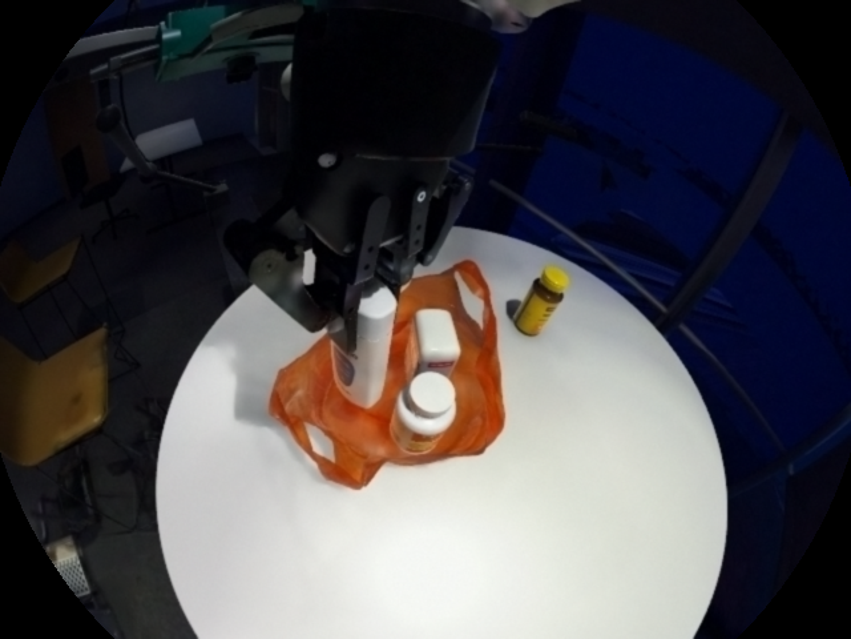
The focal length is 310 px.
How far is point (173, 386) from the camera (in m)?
1.214
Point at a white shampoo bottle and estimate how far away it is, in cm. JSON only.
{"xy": [363, 364], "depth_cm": 19.8}
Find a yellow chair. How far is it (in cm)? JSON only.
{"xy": [87, 392], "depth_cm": 47.3}
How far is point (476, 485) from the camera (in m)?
0.294
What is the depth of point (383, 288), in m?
0.179
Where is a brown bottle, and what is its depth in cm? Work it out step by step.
Location: (536, 304)
Edges: (522, 301), (550, 318)
Size in the image = sqrt((550 - 522)**2 + (318 - 301)**2) = 33 px
True size ~ 4.8 cm
Depth = focal length * true size / size in the image = 310 * 4.8 / 33 = 45.1 cm
